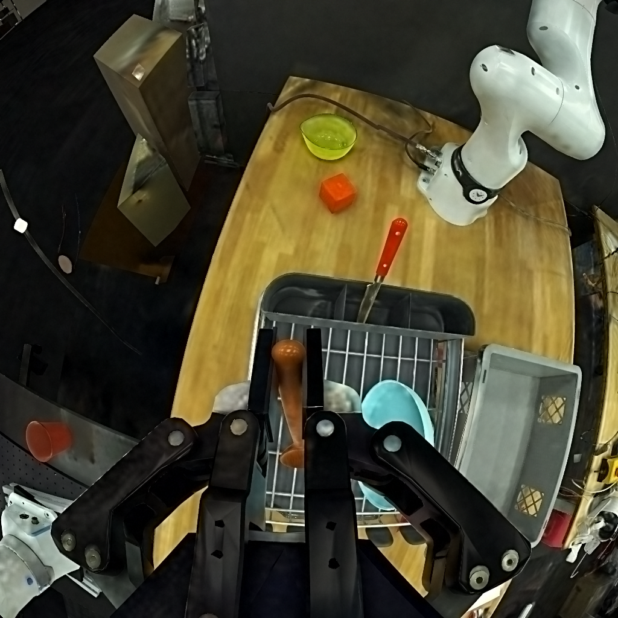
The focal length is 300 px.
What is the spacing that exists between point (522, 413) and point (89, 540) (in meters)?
0.739

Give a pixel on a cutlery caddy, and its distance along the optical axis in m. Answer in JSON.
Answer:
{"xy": [431, 315], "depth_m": 0.482}

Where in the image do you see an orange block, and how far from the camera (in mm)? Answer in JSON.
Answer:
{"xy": [333, 191], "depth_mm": 529}

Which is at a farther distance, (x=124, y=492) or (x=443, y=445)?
(x=443, y=445)

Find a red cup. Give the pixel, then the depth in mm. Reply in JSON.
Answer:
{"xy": [47, 438], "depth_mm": 410}

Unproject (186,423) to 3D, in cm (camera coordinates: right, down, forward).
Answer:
(-3.6, 3.3, 7.8)

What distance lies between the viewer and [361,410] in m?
0.089

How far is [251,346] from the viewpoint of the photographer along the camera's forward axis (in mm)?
395

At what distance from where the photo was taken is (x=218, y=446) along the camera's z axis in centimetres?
7.2

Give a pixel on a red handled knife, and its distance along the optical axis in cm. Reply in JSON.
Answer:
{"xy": [402, 225], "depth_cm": 30.4}

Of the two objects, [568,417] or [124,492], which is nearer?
[124,492]

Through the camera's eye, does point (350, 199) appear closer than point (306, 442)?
No

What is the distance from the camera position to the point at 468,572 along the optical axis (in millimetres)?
43

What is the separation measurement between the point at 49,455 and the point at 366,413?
2.016 ft

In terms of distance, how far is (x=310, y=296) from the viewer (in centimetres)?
46.1

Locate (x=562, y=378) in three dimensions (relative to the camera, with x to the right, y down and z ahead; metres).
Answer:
(0.546, 0.149, 0.470)

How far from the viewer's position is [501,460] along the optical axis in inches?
19.74

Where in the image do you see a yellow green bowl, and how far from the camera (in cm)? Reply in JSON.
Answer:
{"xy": [335, 142], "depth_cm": 61.3}

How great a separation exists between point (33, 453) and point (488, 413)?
921mm

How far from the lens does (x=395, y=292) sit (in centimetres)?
40.7

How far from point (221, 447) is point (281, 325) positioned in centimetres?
41.1

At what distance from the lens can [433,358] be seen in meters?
0.492
